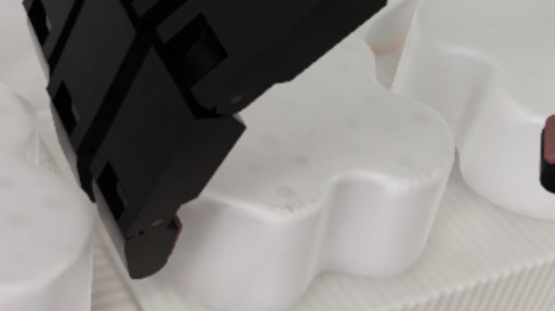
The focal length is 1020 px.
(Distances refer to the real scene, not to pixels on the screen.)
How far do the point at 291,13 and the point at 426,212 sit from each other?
0.149 meters

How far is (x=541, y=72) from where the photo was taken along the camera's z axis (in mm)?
448

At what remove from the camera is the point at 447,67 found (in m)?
0.462

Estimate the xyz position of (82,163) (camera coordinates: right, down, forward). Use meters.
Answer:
(-0.065, 0.003, 0.337)

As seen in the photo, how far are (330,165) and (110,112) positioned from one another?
91 millimetres

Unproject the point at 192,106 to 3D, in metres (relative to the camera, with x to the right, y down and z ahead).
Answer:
(-0.023, -0.014, 0.279)

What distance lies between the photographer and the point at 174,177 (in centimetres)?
29.6

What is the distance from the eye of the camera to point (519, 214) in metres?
0.447

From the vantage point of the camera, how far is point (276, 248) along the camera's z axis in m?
0.356

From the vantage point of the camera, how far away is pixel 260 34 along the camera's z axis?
10.49 inches

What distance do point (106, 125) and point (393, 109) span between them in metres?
0.131

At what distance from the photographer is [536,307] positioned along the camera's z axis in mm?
451

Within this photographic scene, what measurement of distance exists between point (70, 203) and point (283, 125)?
9.3 cm

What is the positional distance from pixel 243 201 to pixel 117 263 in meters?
0.065

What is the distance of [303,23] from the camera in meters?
0.264

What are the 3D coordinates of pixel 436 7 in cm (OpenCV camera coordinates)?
(7.3, -6.8, 47.9)

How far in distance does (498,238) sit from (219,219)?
140mm

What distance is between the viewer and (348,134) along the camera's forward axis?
1.276ft
